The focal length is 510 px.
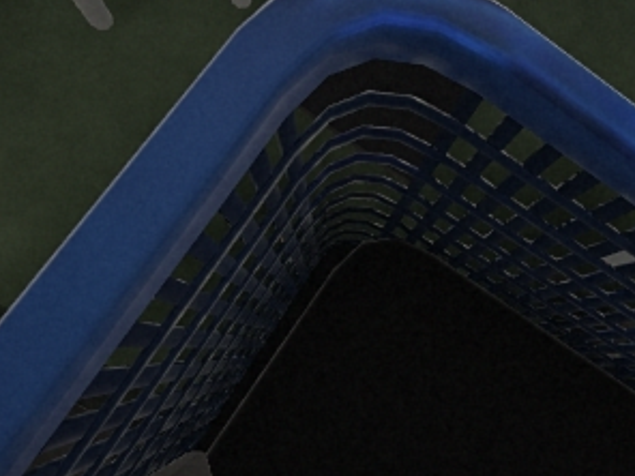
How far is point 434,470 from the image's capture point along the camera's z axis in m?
0.34

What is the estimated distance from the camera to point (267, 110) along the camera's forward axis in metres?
0.18

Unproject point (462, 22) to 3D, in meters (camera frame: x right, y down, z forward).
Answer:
(0.056, -0.081, 0.186)

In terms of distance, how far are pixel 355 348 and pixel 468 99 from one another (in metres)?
0.20

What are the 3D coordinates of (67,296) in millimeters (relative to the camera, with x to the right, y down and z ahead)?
(-66, 17, 171)

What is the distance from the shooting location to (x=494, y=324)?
0.36 m

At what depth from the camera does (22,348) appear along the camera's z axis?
168 mm

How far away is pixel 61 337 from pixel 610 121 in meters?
0.20

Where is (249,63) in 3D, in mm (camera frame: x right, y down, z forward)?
(-18, -58, 183)

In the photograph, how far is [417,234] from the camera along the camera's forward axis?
410 mm

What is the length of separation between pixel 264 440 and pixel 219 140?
23.6 centimetres

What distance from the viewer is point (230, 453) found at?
350 millimetres

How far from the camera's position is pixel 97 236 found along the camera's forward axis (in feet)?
0.57

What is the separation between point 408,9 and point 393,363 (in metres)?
0.24

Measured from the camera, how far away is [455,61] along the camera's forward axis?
201 millimetres

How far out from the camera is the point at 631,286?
26.4 cm
